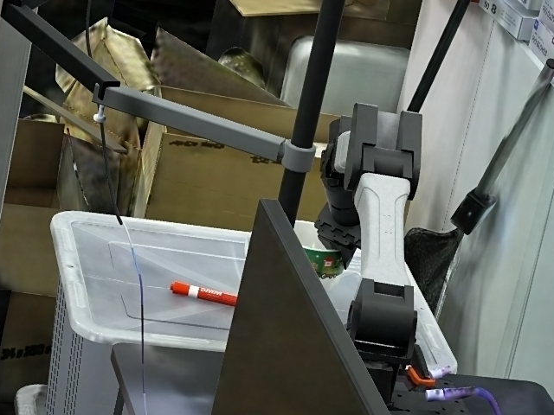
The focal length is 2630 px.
Operator: What is the depth value of the spot at (261,333)?
Robot: 2.8 m
Operator: how far away is the spot at (472,389) from the camera in this shot
Robot: 3.3 m
Operator: Check which of the spot at (357,385) and the spot at (180,411) is farther from the camera.
Robot: the spot at (180,411)
Operator: For this photo, is the spot at (327,354) or the spot at (166,357) closer to the camera?
Robot: the spot at (327,354)
Operator: What is the depth value of the spot at (3,69)?
Robot: 3.9 m
